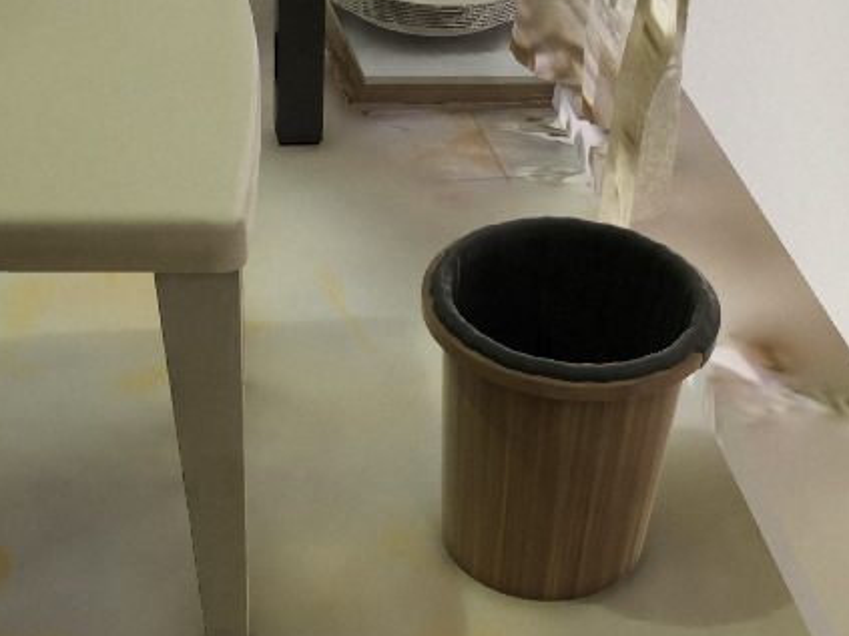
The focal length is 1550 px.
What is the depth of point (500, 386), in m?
1.22
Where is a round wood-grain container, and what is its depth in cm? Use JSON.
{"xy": [522, 476], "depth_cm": 126.0}
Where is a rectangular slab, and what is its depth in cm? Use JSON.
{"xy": [352, 89], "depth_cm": 204.4}
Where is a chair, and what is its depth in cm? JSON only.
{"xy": [139, 83], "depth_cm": 113.9}
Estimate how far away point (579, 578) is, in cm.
133.4
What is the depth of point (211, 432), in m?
1.11
